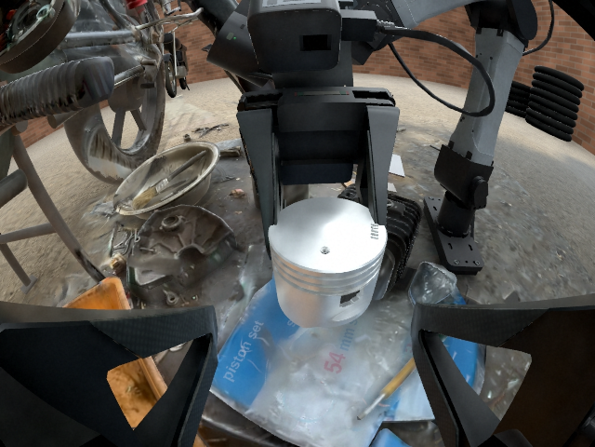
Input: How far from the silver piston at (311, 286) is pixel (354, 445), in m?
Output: 0.20 meters
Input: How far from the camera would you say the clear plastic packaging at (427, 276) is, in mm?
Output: 301 millimeters
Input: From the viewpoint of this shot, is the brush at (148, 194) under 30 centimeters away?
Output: No
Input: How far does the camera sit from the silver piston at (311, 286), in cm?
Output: 10 centimeters
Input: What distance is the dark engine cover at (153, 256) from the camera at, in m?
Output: 0.36 meters
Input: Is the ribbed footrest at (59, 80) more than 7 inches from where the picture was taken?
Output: No
